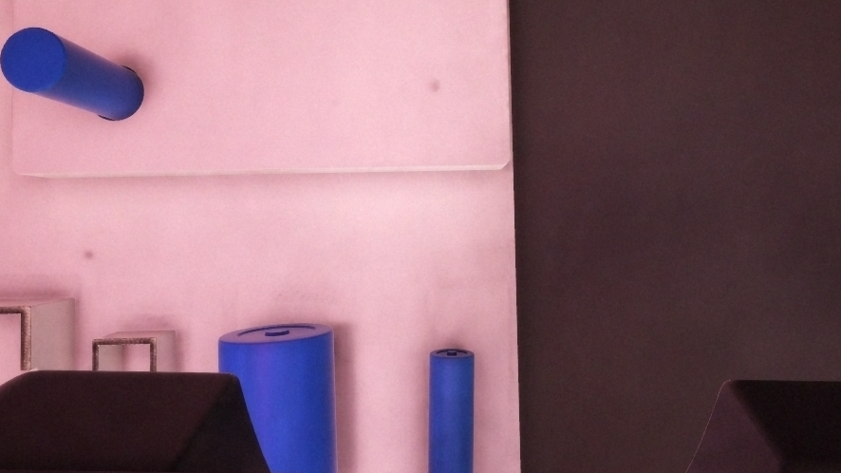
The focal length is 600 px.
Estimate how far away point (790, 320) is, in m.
0.205
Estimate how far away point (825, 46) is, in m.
0.209
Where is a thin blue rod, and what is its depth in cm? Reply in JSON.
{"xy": [442, 382], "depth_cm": 18.1}
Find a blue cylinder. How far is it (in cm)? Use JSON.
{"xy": [113, 85], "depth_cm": 16.7}
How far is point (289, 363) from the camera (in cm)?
16.3
